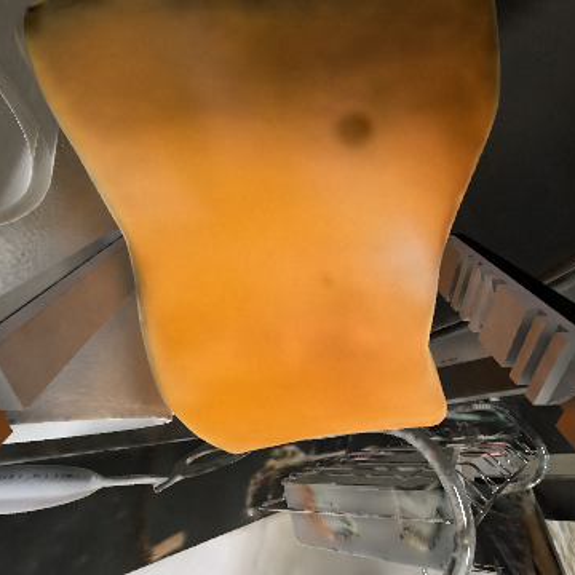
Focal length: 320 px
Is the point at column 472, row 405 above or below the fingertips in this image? below
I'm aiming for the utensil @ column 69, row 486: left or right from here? left
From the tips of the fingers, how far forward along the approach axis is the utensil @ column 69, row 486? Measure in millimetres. 52
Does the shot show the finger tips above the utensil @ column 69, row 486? yes
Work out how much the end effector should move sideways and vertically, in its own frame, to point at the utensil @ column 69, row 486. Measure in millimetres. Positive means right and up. -153, -189
